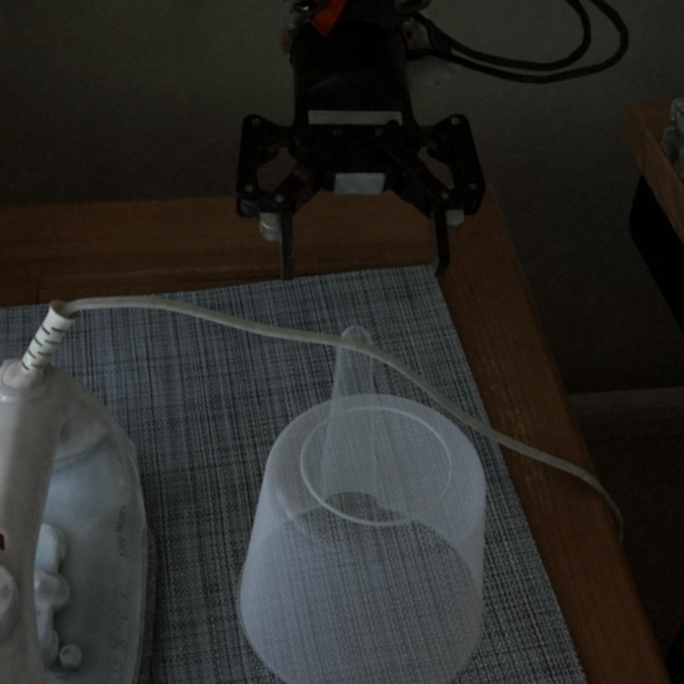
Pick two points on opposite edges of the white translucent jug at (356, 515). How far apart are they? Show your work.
True size ~ 10.9 cm
Endpoints: (255, 514), (485, 517)
Size in pixels = sqrt((485 - 255)**2 + (517 - 514)**2) = 230 px
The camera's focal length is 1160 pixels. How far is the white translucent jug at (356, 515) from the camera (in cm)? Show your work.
Depth = focal length * true size / size in pixels = 1160 * 10.9 / 230 = 55.0 cm
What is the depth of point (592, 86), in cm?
117.0
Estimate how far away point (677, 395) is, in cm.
152.7
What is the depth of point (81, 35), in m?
1.054
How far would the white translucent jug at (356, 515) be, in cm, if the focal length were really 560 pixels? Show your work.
Depth = focal length * true size / size in pixels = 560 * 10.9 / 230 = 26.5 cm
